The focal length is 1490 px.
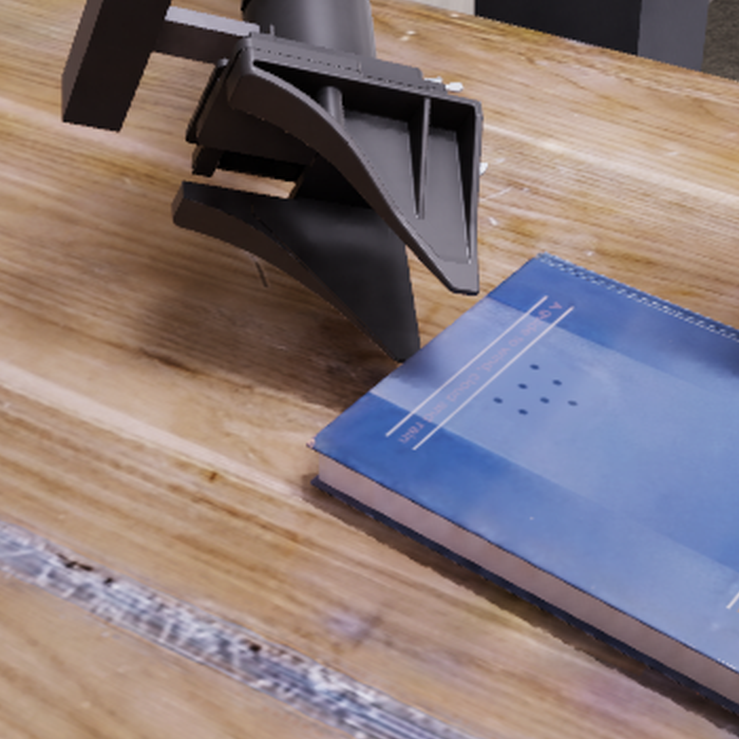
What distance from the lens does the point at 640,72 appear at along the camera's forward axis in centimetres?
84.0

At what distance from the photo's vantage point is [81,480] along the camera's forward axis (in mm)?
605

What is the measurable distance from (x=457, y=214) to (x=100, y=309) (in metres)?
0.192

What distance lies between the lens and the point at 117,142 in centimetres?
80.9

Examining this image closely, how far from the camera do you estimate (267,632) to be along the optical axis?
1.764 feet

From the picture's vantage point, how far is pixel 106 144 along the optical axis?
807 mm

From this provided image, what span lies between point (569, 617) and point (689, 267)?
22.8cm

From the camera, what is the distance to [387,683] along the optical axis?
517 millimetres

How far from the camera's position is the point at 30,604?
55.4 cm

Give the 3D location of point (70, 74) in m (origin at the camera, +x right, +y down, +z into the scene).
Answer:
(-0.124, -0.122, 0.629)

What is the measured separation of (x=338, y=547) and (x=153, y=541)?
7.3 cm

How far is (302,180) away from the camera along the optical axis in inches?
25.23

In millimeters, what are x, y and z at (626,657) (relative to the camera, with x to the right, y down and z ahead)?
(91, 102, 520)

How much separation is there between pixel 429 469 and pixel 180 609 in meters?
0.107

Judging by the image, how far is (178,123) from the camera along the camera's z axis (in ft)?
2.694

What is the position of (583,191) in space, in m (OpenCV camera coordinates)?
(0.108, -0.089, 0.751)

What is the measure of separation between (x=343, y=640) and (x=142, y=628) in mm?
74
